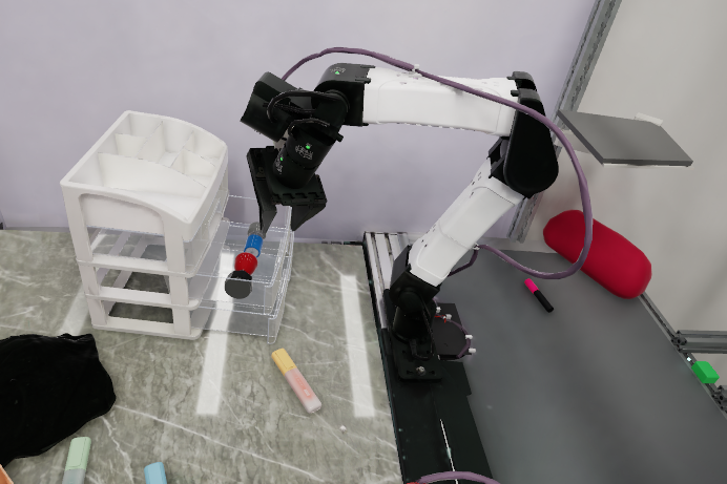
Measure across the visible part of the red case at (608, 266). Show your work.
Physical size ≈ 10.3 cm
Edges: (597, 283), (629, 240)
Size in the image = √((629 - 597)² + (283 - 240)²) = 54 px
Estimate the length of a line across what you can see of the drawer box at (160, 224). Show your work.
Physical size ≈ 33.9 cm
Edges: (66, 214), (294, 240)
Size in the image = √((294 - 66)² + (240 - 214)²) = 229 px
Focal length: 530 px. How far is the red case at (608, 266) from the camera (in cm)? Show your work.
Depth = focal length · physical size / size in the image = 530 · 10.3 / 54 = 101.1 cm
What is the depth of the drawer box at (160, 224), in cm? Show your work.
Depth = focal length · physical size / size in the image = 530 · 33.9 / 229 = 78.5 cm
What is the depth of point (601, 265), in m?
1.06
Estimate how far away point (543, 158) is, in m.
0.63
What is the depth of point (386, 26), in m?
0.89
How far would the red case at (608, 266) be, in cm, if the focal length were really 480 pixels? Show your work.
Depth = focal length · physical size / size in the image = 480 · 10.3 / 54 = 91.6 cm
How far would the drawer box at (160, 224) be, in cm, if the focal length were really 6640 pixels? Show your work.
Depth = focal length · physical size / size in the image = 6640 · 33.9 / 229 = 983.0 cm
